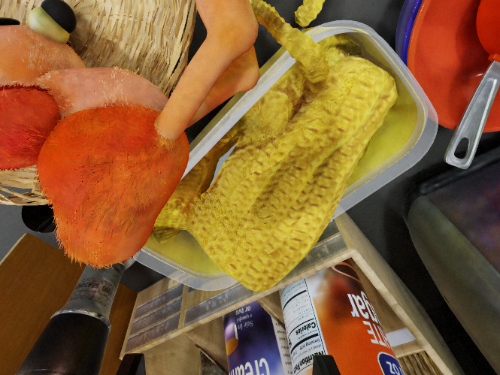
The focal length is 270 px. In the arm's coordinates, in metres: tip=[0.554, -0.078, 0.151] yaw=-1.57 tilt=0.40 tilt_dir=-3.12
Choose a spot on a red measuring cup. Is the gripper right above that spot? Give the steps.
Red measuring cup: at (489, 23)
Where the gripper would land: (227, 202)
Offset right in the picture: about 0.160 m
Offset up in the picture: about 0.113 m
Picture right, in the arm's axes = (cos(yaw), sin(yaw)) = (cos(-1.57), sin(-1.57)) = (0.001, -1.000)
Picture up, in the arm's axes = (-sin(yaw), cos(yaw)) = (1.000, 0.001)
Move = offset right * picture right + offset up * picture up = 0.160 * (0.001, -1.000) + 0.113 * (1.000, 0.001) = (0.113, -0.160) m
Goal = tip + move = (0.554, -0.078) + (0.113, -0.160) = (0.667, -0.238) m
Distance to move = sqrt(0.113^2 + (-0.160)^2) = 0.196 m
Lined up (within 0.02 m)? 0.196 >= 0.02, so no
